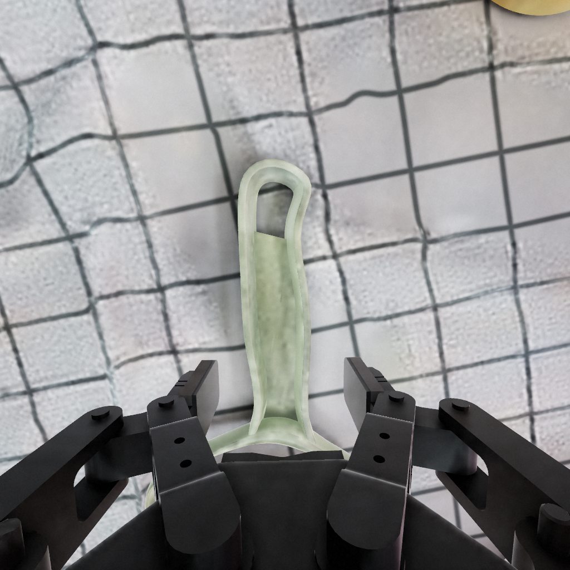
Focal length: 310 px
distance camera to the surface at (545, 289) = 17.2 cm
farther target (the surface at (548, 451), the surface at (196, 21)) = the surface at (548, 451)
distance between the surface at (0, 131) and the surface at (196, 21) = 11.0 cm
